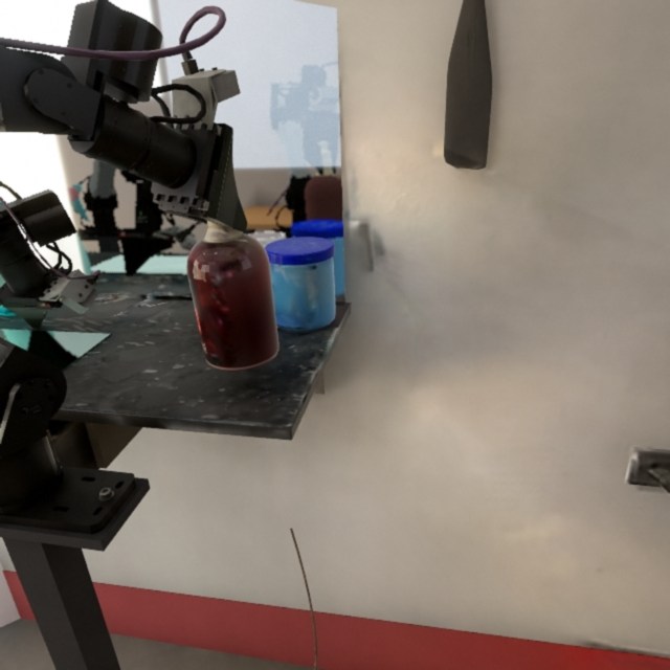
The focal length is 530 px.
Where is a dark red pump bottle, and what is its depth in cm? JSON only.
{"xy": [242, 302], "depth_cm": 61.6}
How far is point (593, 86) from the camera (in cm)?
75.7
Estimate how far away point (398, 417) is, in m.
1.050
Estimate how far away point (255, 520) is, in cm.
123.6
